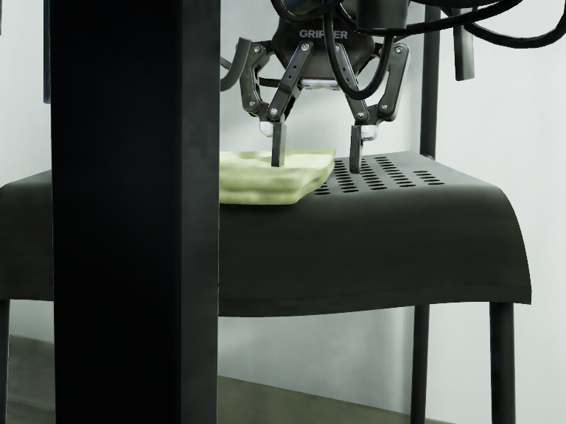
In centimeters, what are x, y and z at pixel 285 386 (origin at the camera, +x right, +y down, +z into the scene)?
(0.3, 23.0, 131.9)

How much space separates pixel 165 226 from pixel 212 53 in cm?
9.0

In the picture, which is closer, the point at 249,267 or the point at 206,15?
the point at 206,15

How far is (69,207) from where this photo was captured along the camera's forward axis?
19.97 inches

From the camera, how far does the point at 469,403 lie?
120.0 cm

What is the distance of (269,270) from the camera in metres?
0.709

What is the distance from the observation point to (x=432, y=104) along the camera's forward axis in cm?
106.1

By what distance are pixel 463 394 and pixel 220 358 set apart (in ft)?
1.118

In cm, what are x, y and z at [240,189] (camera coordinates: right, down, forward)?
(-3.1, -1.7, 74.1)

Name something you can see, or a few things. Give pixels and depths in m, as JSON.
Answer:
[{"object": "black chair", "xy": [463, 249], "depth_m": 0.709}]

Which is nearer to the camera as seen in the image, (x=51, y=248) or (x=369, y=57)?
(x=51, y=248)

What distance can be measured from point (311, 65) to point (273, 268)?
191mm

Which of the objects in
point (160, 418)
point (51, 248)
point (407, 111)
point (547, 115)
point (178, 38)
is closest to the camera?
point (178, 38)

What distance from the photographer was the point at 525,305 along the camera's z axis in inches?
45.33

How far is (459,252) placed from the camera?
27.86 inches

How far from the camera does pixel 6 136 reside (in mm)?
1491

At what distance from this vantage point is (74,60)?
0.495m

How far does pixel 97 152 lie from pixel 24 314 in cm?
108.4
